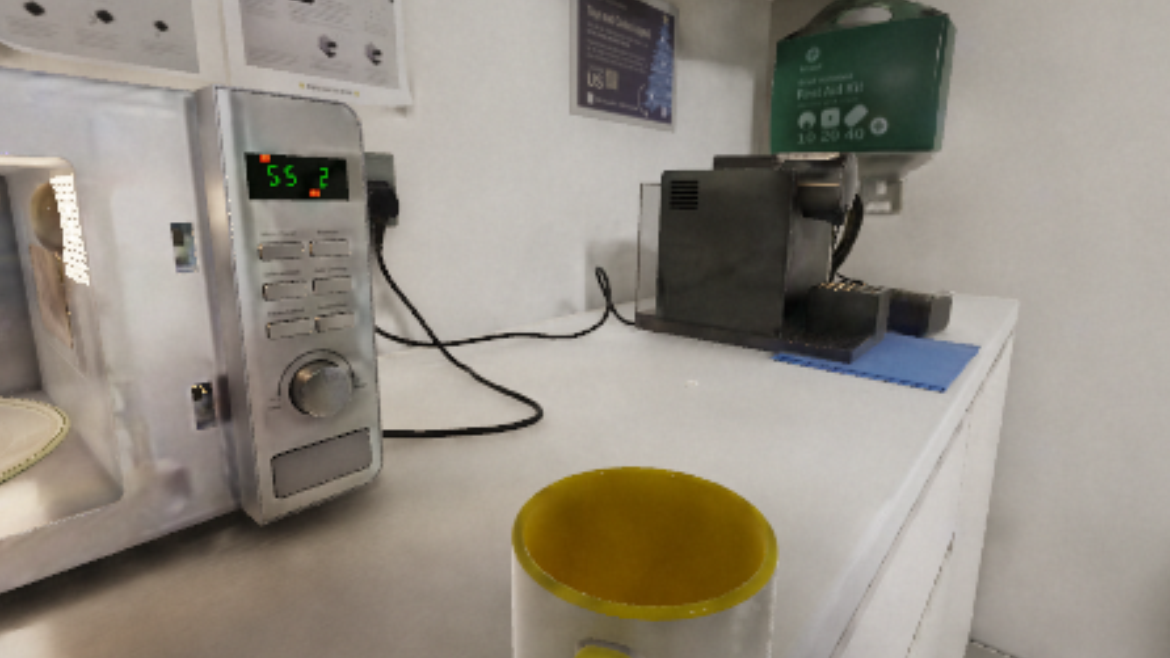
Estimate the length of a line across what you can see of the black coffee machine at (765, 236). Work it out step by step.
Real span ≈ 26.0 cm
Opposite edges: (761, 351), (768, 155)
Span in pixels = sqrt((768 - 761)^2 + (351 - 155)^2) = 196 px
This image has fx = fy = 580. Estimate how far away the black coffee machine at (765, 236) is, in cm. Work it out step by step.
Depth = focal length * real span / span in pixels = 580 * 26.0 / 196 = 76.9 cm
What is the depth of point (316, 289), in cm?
33.8
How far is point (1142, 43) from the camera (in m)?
1.027
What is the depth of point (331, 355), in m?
0.353
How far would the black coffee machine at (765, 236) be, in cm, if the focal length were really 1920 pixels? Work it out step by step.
Depth = focal length * real span / span in pixels = 1920 * 26.0 / 196 = 254.7 cm
